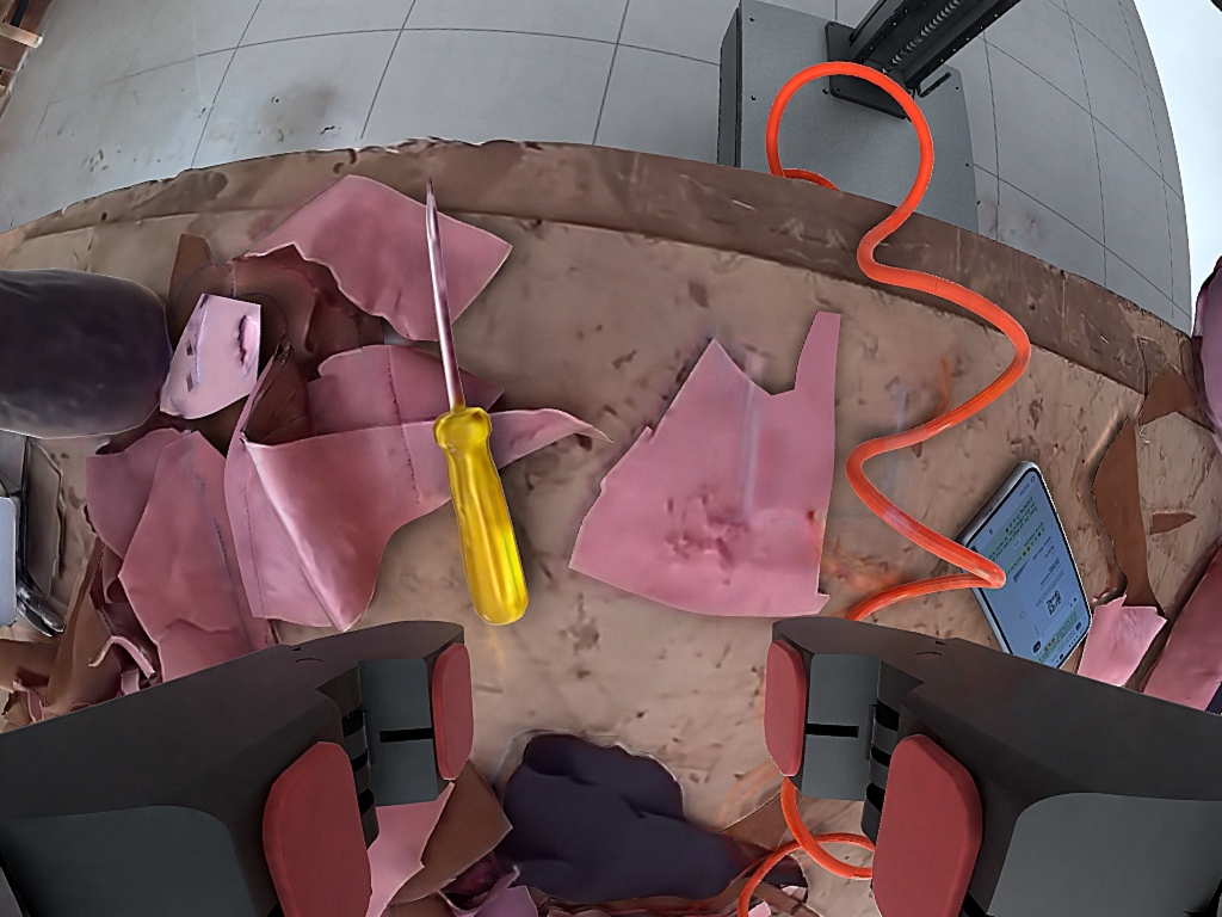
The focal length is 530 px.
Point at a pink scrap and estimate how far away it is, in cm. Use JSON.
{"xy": [689, 543], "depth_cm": 23.9}
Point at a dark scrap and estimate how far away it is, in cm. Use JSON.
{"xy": [579, 792], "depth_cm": 24.5}
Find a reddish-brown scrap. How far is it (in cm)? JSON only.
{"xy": [1162, 400], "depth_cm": 25.0}
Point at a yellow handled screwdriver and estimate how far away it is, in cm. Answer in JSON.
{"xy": [495, 530], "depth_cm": 20.9}
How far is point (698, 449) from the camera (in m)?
0.233
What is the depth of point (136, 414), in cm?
19.1
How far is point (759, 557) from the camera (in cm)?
24.1
